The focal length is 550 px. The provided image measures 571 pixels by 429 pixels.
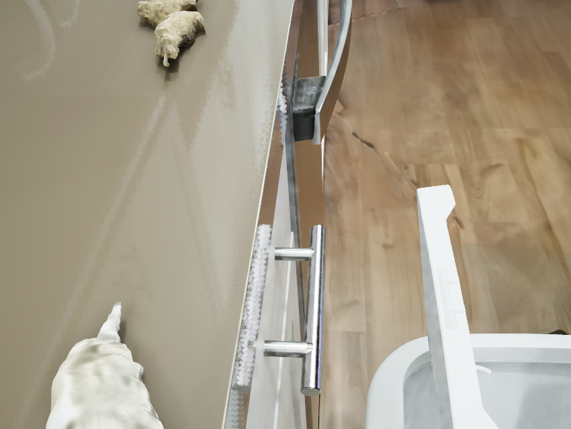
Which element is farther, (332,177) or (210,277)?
(332,177)

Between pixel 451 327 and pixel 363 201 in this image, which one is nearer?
pixel 451 327

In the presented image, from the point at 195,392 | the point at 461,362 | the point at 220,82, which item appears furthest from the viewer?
the point at 220,82

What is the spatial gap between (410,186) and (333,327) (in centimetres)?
55.3

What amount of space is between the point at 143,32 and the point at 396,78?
6.014 ft

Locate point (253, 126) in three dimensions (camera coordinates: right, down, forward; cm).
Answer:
(-1.6, -4.5, 28.1)

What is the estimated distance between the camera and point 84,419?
0.467ft

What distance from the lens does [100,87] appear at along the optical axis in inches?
12.58

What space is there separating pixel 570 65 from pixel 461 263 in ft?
3.810

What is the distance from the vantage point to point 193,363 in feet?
0.597

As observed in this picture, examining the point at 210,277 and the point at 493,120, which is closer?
the point at 210,277

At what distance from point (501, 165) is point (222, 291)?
163.1 centimetres

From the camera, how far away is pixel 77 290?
0.208 meters

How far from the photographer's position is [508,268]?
4.518 ft

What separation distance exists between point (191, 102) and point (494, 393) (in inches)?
19.96

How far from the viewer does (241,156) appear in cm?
26.3

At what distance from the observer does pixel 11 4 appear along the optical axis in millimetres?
422

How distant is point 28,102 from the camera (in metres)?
0.312

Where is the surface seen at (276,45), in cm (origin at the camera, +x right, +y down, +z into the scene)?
(-0.6, -10.7, 34.6)

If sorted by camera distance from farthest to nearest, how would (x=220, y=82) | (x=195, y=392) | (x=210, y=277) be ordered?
(x=220, y=82) > (x=210, y=277) > (x=195, y=392)

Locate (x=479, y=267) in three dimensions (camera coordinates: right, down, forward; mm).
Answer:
(489, 133, 1386)

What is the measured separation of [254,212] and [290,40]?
181 mm

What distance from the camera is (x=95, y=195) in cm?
24.8
